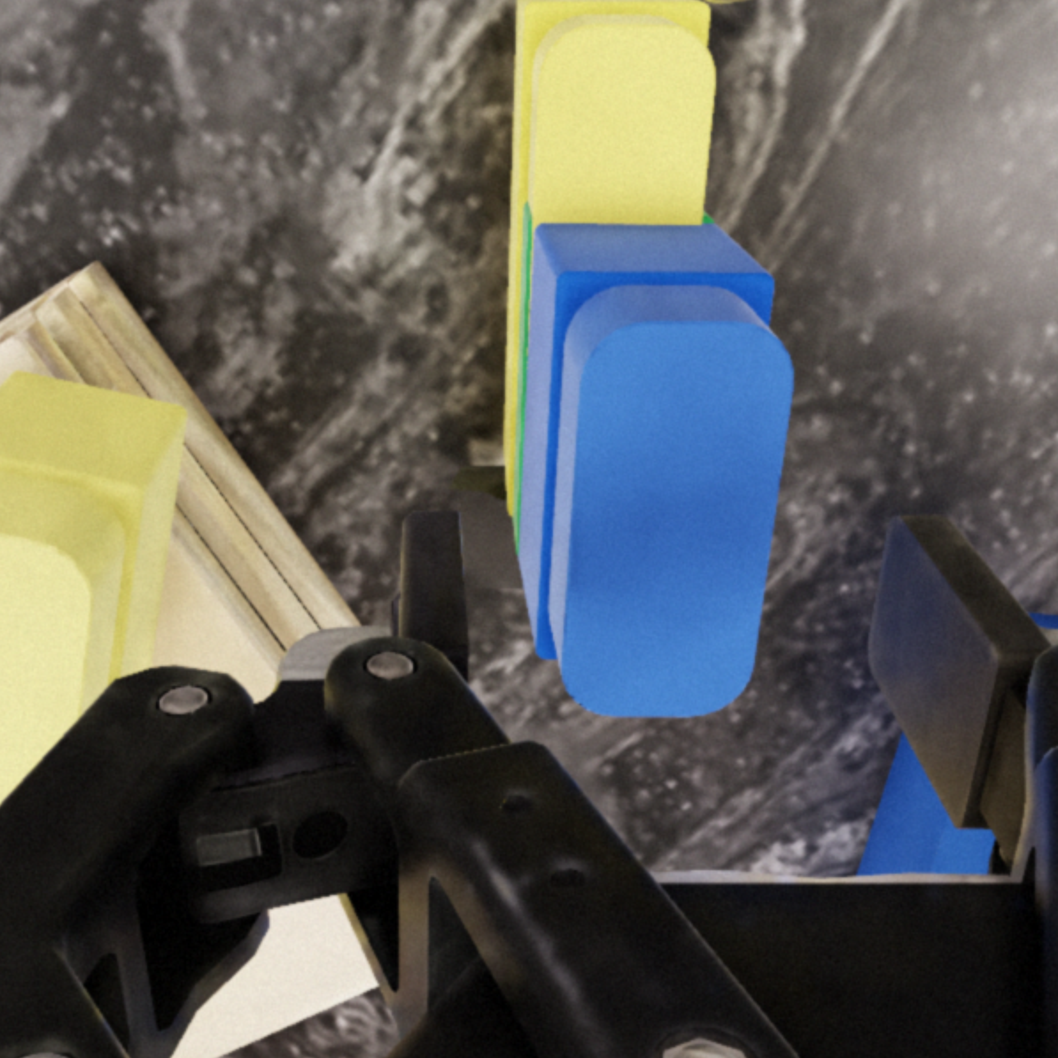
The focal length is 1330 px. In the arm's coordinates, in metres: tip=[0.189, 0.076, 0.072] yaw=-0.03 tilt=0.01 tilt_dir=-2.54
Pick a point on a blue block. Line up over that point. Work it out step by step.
Blue block: at (709, 376)
Where the gripper would land: (648, 519)
Offset right in the image ~ 0.007 m
Offset up in the image ~ 0.020 m
Image right, in the arm's axes = (cos(yaw), sin(yaw)) = (cos(-0.03), sin(-0.03)) = (1.000, -0.030)
Image up, in the arm's axes = (-sin(yaw), cos(yaw)) = (0.030, 1.000)
Move = offset right * image right + offset up * image up = 0.007 * (1.000, -0.030) + 0.020 * (0.030, 1.000) = (0.008, 0.020) m
New position = tip + move = (0.189, 0.076) + (0.008, 0.020) = (0.197, 0.096) m
Distance to move = sqrt(0.008**2 + 0.020**2) = 0.022 m
Already lined up (within 0.02 m)? 0.022 >= 0.02, so no
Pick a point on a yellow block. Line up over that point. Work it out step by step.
Yellow block: at (615, 82)
Where the gripper would land: (648, 519)
Offset right in the image ~ -0.002 m
Offset up in the image ~ 0.050 m
Image right, in the arm's axes = (cos(yaw), sin(yaw)) = (cos(-0.03), sin(-0.03)) = (1.000, -0.030)
Image up, in the arm's axes = (-sin(yaw), cos(yaw)) = (0.030, 1.000)
Move = offset right * image right + offset up * image up = -0.002 * (1.000, -0.030) + 0.050 * (0.030, 1.000) = (-0.001, 0.050) m
New position = tip + move = (0.189, 0.076) + (-0.001, 0.050) = (0.188, 0.126) m
Distance to move = sqrt((-0.001)**2 + 0.050**2) = 0.050 m
Already lined up (within 0.02 m)? 0.050 >= 0.02, so no
